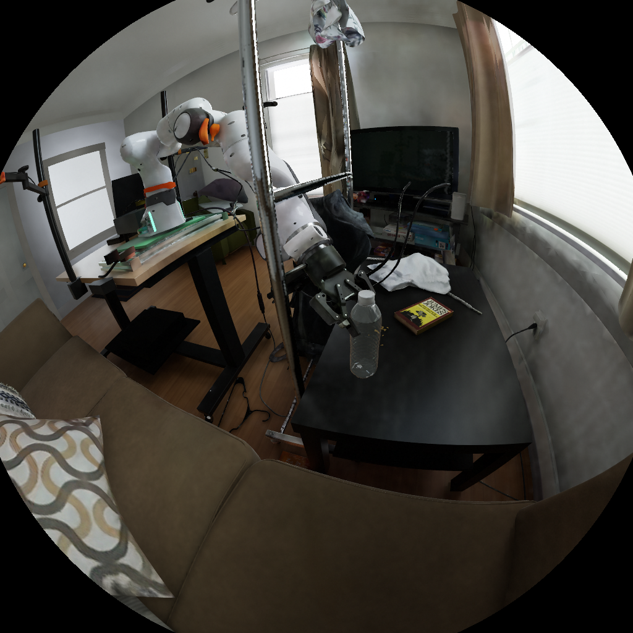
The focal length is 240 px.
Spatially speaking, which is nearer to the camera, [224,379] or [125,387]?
[125,387]

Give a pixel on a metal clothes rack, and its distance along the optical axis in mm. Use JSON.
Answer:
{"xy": [255, 125], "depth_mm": 223}

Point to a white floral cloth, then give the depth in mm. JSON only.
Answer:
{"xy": [324, 46], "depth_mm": 423}

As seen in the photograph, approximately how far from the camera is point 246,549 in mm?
243

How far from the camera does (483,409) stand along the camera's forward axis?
428mm

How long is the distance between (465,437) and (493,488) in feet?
1.841

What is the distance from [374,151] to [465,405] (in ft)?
6.571

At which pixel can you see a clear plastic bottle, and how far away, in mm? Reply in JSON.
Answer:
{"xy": [361, 348], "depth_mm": 452}

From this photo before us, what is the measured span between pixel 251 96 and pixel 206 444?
61.4 cm

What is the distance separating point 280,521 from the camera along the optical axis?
289 millimetres

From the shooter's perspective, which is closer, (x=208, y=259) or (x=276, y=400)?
(x=208, y=259)

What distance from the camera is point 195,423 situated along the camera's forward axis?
1.556 feet

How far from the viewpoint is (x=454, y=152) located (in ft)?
4.093

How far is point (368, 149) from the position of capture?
5.463ft

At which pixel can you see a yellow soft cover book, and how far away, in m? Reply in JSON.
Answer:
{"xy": [414, 317], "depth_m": 0.694}

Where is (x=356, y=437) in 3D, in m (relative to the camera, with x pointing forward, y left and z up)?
(0.440, -0.081, -0.248)

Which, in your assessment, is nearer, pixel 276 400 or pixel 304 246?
pixel 304 246

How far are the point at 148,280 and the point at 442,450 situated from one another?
878 mm

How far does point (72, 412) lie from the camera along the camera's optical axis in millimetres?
437

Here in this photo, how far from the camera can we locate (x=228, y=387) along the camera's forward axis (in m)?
1.014

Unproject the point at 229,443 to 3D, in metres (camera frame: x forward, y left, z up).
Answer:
(0.434, 0.185, -0.269)
